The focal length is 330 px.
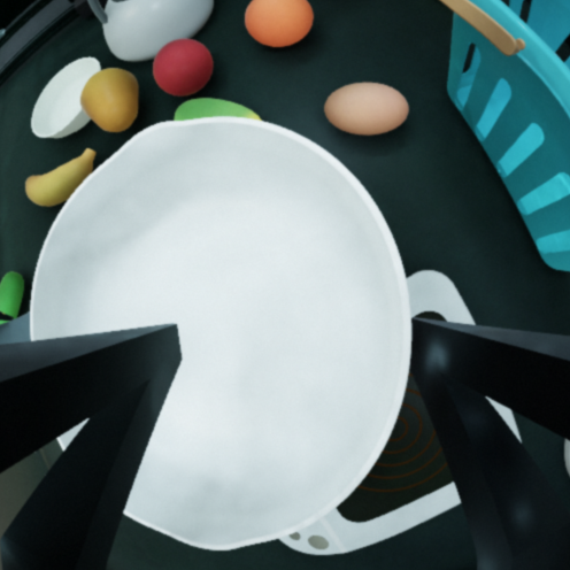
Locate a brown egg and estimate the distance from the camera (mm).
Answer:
(384,107), 189 mm

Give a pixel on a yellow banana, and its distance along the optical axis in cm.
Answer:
(37, 187), 23.2 cm

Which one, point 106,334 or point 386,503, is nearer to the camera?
point 106,334

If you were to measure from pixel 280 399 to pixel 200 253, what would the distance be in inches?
2.07

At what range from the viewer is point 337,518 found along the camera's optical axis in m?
0.174

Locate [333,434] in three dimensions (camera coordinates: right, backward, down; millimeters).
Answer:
(13, -82, 41)

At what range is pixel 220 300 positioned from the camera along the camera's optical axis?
101mm

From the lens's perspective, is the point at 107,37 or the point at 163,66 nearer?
the point at 163,66

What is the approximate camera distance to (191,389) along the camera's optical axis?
3.93 inches

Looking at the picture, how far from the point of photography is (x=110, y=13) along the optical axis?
0.673 feet

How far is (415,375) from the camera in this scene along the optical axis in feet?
0.224

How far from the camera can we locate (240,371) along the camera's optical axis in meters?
0.097

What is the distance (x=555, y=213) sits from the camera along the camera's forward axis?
0.150 metres

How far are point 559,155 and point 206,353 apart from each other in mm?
195

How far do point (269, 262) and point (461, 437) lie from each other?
0.070m

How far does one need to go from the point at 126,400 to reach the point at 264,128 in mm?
67

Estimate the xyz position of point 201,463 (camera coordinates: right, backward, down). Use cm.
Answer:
(-2.7, -9.3, 5.8)

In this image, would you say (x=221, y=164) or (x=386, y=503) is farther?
(x=386, y=503)

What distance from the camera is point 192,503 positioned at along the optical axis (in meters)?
0.081

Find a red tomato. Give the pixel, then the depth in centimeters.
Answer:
(185,61), 20.5 centimeters
